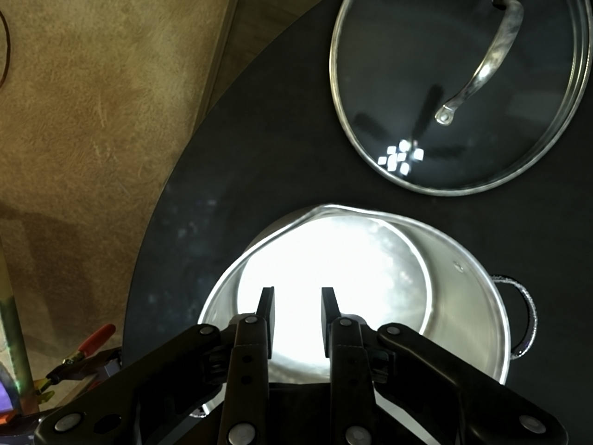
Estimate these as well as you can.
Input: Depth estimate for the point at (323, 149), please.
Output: It's roughly 30.7 cm from the lens.
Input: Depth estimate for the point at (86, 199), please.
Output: It's roughly 105.7 cm from the lens.
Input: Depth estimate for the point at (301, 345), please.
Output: It's roughly 34.7 cm from the lens.
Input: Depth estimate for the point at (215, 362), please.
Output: It's roughly 11.4 cm from the lens.
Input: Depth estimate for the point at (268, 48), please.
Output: It's roughly 28.7 cm from the lens.
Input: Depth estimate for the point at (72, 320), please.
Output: It's roughly 115.5 cm from the lens.
